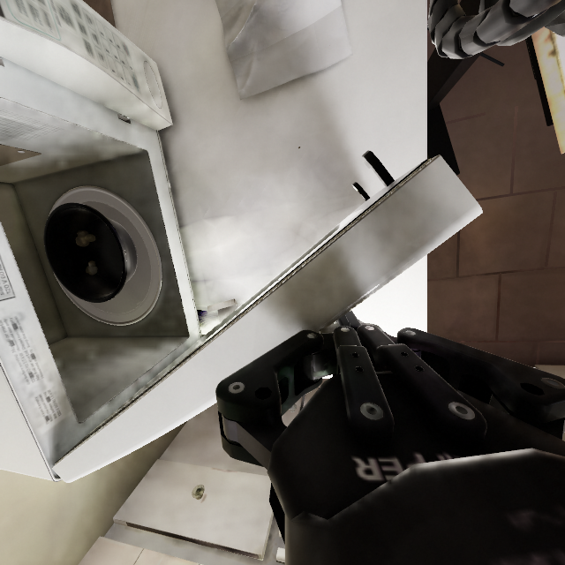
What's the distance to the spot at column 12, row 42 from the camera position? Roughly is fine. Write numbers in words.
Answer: twenty-two centimetres
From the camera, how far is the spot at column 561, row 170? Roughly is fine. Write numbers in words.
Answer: eighty-nine centimetres
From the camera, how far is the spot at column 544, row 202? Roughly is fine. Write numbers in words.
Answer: ninety-two centimetres
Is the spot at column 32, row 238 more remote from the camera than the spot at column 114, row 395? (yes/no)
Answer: yes
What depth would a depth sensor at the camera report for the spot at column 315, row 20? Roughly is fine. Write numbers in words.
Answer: thirty-five centimetres
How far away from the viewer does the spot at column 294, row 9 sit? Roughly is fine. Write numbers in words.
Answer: thirty-four centimetres
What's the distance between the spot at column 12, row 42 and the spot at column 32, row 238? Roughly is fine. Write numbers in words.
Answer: forty-three centimetres
